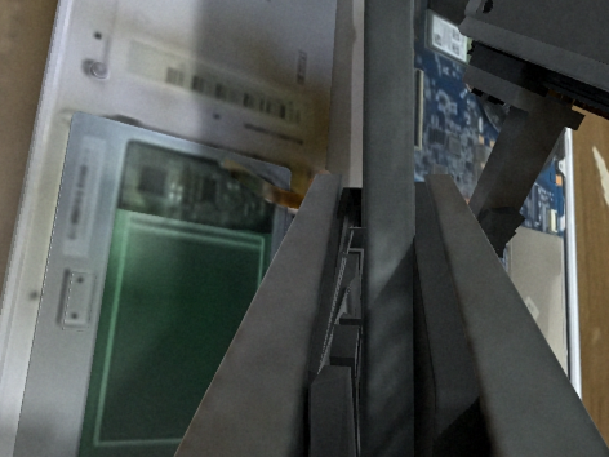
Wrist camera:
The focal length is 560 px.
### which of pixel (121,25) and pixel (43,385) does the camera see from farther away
pixel (121,25)

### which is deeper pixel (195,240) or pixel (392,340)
pixel (195,240)

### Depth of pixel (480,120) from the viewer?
about 24.4 centimeters

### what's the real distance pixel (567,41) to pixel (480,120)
about 9.3 centimeters

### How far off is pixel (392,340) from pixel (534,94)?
about 13.8 centimeters

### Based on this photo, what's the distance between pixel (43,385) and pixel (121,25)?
about 10.2 centimeters

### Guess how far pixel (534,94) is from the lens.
about 17.0 centimeters

